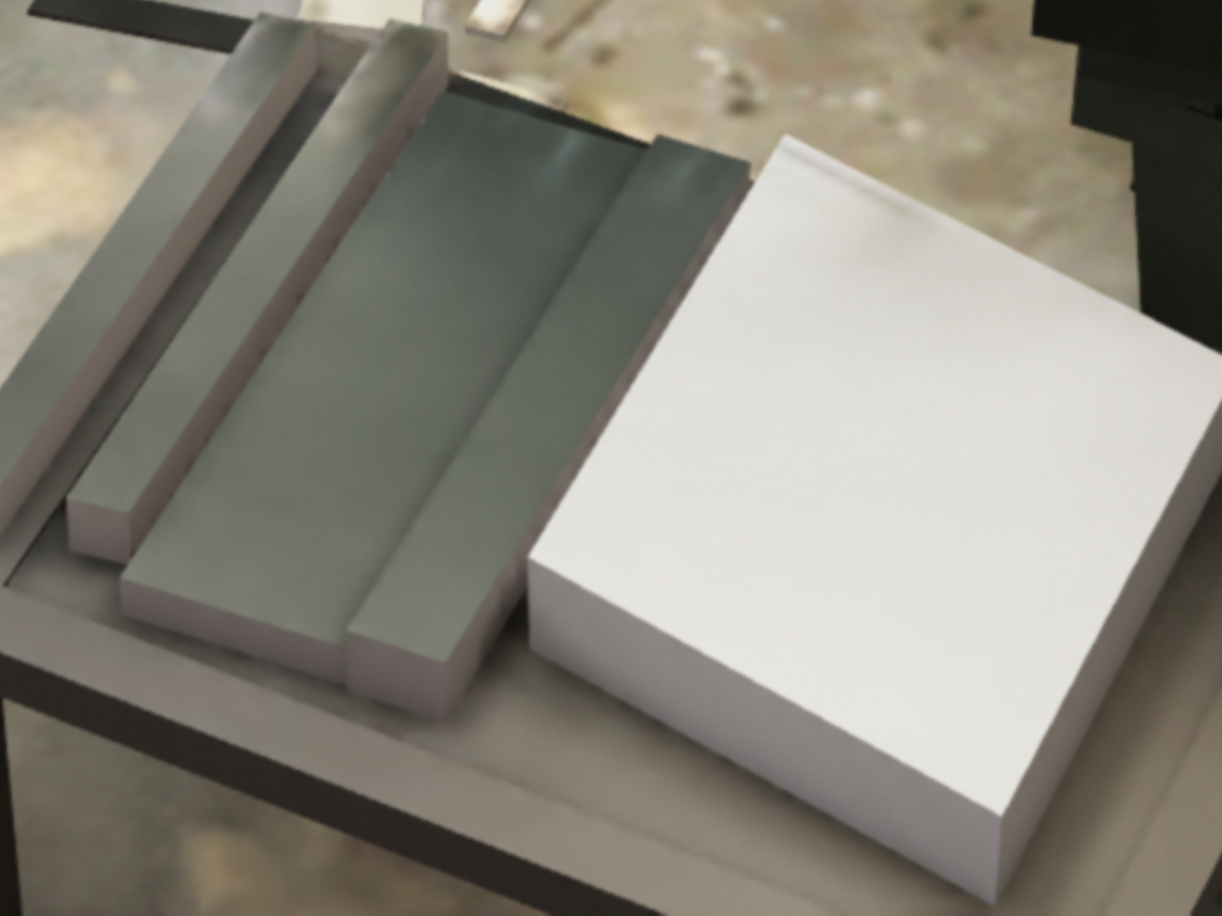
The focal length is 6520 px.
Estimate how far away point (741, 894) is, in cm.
252.5
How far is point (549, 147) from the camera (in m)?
2.758
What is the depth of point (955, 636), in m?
2.539
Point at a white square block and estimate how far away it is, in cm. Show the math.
Location: (837, 563)
Edge pixels: (635, 382), (1132, 643)
Size in the image = sqrt((1132 - 635)^2 + (643 - 382)^2) = 561 px
True size: about 22.5 cm
Distance = focal length * true size / size in the image = 6520 * 22.5 / 561 = 261.5 cm
